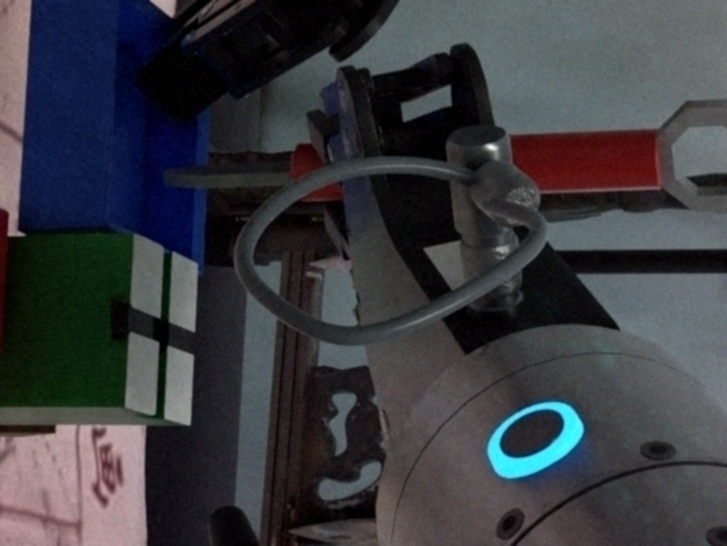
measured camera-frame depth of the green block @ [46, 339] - 0.445 metres.
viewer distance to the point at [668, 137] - 0.427 metres.
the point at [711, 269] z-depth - 0.601 metres.
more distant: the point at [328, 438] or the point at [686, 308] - The point at [686, 308].
